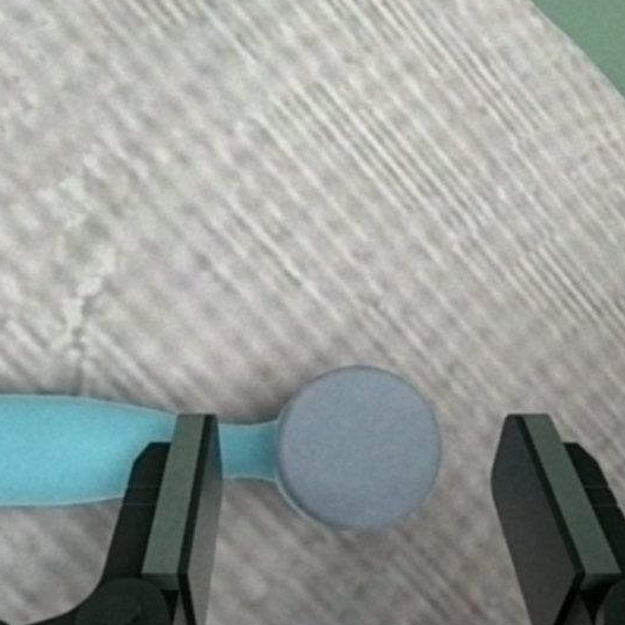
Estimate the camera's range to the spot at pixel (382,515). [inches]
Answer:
4.7 in.
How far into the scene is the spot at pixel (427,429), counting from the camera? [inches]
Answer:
4.9 in.
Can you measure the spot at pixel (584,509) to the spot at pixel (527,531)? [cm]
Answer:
1.3 cm.
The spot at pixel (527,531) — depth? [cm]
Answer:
11.4 cm.
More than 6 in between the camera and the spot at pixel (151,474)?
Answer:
No.
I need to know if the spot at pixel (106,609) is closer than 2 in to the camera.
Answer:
No.
